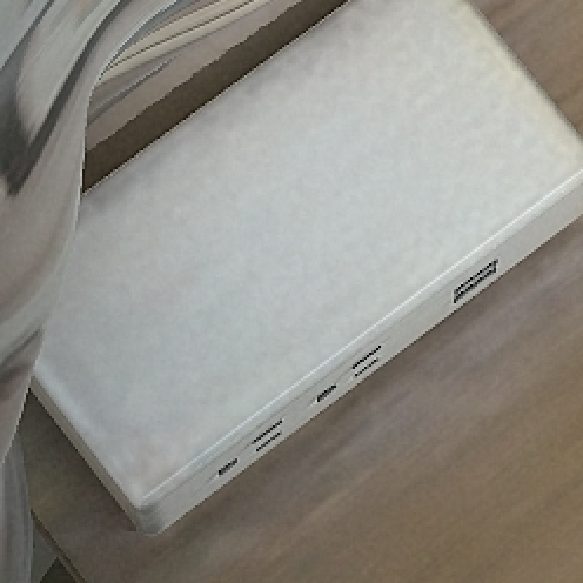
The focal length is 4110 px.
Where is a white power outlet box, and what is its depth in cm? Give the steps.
Pixel: (271, 285)
Opposite edges: (51, 416), (521, 61)
Size in the image = √((521 − 51)² + (416 − 61)²) = 589 px
Real size ≈ 14.1 cm
Depth = focal length × real size ÷ size in the image = 4110 × 14.1 ÷ 589 = 98.4 cm
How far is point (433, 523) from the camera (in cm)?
102.1
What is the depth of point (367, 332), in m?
0.982
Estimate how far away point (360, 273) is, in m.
0.985
